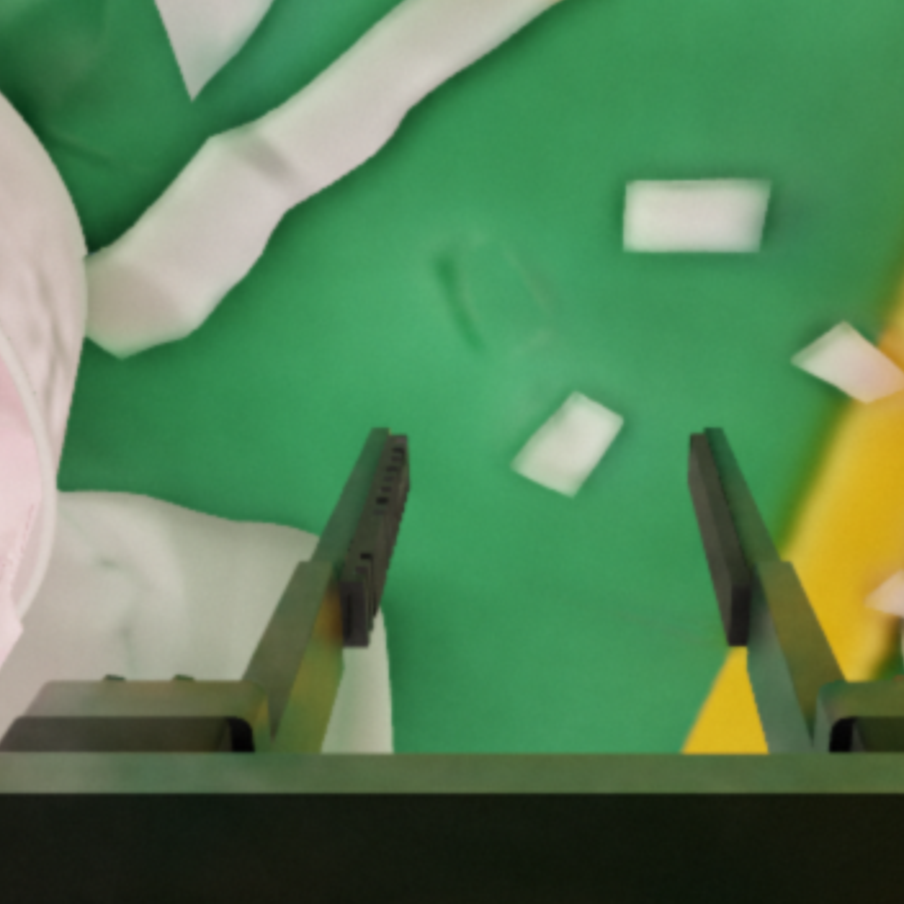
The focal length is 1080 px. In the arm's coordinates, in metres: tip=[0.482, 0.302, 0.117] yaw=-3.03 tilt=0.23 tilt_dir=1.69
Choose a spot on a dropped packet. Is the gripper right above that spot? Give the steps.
Dropped packet: pixel (735, 225)
Where the gripper would land: (548, 239)
Error right in the image ≈ 0.050 m
Error up in the image ≈ 0.006 m
Image right, in the arm's axes = (cos(yaw), sin(yaw)) = (cos(-3.03), sin(-3.03)) = (-0.994, -0.111)
Image up, in the arm's axes = (-sin(yaw), cos(yaw)) = (0.111, -0.994)
Move = error right × image right + error up × image up = 0.050 × (-0.994, -0.111) + 0.006 × (0.111, -0.994) = (-0.049, -0.012) m
Target = tip + move = (0.482, 0.302) + (-0.049, -0.012) = (0.433, 0.290) m
Length of the move = √((-0.049)² + (-0.012)²) = 0.050 m
Lined up (within 0.02 m)? 0.050 ≥ 0.02, so no
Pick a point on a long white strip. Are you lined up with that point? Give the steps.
Long white strip: pixel (148, 266)
Where the gripper would land: (548, 239)
Error right in the image ≈ -0.105 m
Error up in the image ≈ 0.001 m
Image right, in the arm's axes = (cos(yaw), sin(yaw)) = (cos(-3.03), sin(-3.03)) = (-0.994, -0.111)
Image up, in the arm's axes = (-sin(yaw), cos(yaw)) = (0.111, -0.994)
Move = error right × image right + error up × image up = -0.105 × (-0.994, -0.111) + 0.001 × (0.111, -0.994) = (0.104, 0.011) m
Target = tip + move = (0.482, 0.302) + (0.104, 0.011) = (0.586, 0.313) m
Length of the move = √(0.104² + 0.011²) = 0.105 m
Lined up (within 0.02 m)? 0.105 ≥ 0.02, so no
